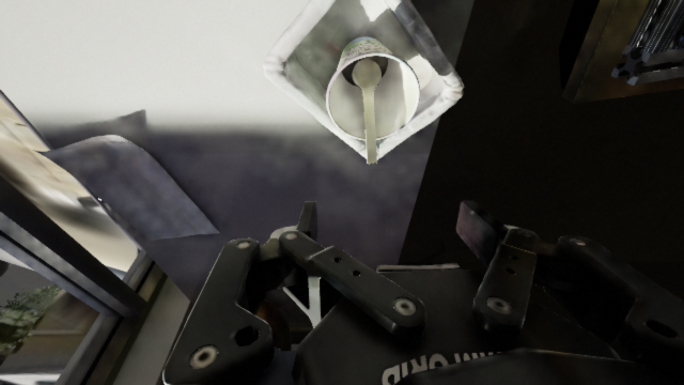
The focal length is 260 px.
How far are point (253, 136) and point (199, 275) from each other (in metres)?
0.524

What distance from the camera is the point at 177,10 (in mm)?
313

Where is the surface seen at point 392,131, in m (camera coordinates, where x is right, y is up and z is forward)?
(0.054, 0.065, 0.277)

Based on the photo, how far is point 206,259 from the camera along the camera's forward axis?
2.260ft

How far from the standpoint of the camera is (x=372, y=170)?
1.593 ft

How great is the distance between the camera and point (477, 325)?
72 millimetres

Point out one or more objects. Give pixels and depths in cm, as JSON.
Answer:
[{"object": "white spoon", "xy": [366, 77], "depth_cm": 32.5}, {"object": "dark rectangular sheet", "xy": [97, 162], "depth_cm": 45.8}]

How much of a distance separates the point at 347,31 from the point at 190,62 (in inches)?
8.53

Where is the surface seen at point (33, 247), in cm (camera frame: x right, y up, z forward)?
(-64.9, -11.6, 55.0)

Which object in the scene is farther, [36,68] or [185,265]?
[185,265]

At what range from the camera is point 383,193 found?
526 mm

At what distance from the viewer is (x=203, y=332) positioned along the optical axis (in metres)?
0.067

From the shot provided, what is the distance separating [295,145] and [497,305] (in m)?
0.411

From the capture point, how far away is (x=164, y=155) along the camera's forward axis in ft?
1.506

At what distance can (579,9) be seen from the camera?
1.179 feet

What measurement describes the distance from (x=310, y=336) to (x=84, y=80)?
19.86 inches

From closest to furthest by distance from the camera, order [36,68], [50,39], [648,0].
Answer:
[648,0] < [50,39] < [36,68]

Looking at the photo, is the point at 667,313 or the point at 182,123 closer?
the point at 667,313
